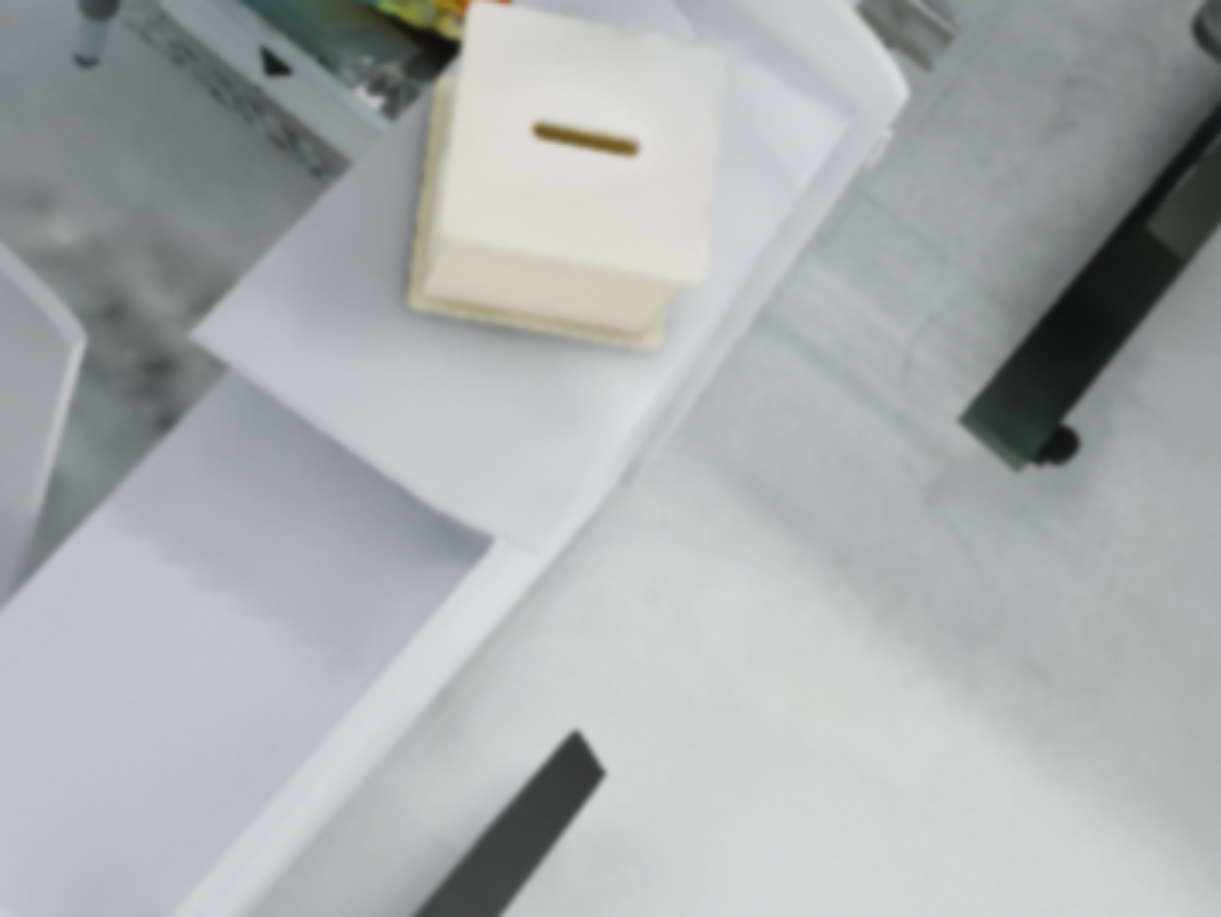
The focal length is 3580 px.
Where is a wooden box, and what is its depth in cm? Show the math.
Pixel: (559, 155)
Endpoints: (543, 331), (597, 24)
Size in pixels = √((597 − 543)² + (331 − 24)²) = 312 px
True size ≈ 19.7 cm
Depth = focal length × true size / size in pixels = 3580 × 19.7 / 312 = 226.0 cm
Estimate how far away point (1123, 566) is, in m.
3.260
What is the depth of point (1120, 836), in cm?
315.4
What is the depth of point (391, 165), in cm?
227.2
